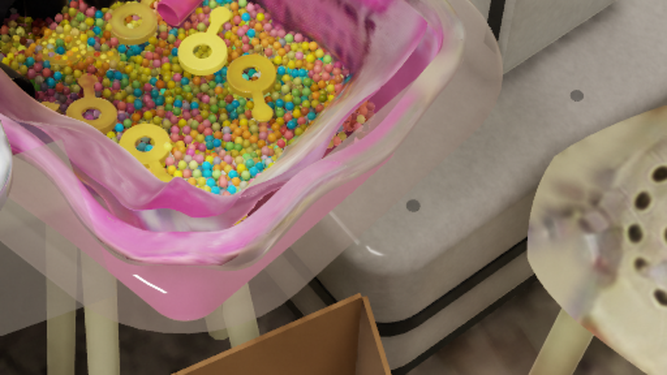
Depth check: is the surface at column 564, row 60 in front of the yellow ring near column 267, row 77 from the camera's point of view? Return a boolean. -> false
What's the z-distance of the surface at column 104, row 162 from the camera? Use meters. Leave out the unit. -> 1.025
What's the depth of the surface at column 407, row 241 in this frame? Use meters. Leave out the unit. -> 1.484
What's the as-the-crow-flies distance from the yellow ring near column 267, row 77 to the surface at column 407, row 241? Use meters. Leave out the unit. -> 0.346
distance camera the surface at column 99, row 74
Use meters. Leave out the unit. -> 1.178
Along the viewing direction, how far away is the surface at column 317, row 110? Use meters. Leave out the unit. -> 1.166
